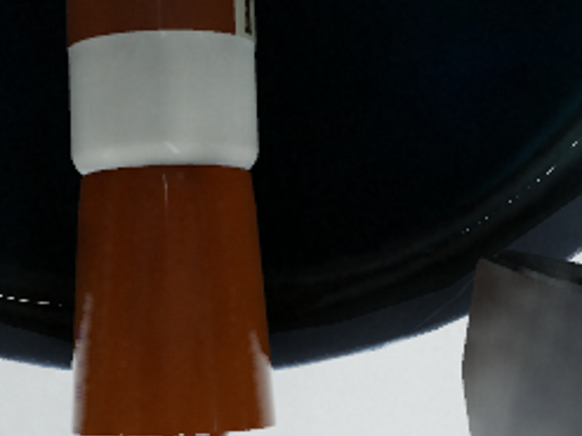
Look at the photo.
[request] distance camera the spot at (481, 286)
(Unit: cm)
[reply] 9.2 cm or so.
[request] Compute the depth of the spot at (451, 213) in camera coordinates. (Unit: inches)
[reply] Somewhere near 5.1 in.
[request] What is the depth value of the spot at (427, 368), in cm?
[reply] I'd say 28.1 cm.
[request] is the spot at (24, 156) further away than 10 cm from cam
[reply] yes
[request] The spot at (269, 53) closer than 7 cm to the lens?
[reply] no
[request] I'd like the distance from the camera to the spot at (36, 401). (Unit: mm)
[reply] It's roughly 290 mm from the lens.
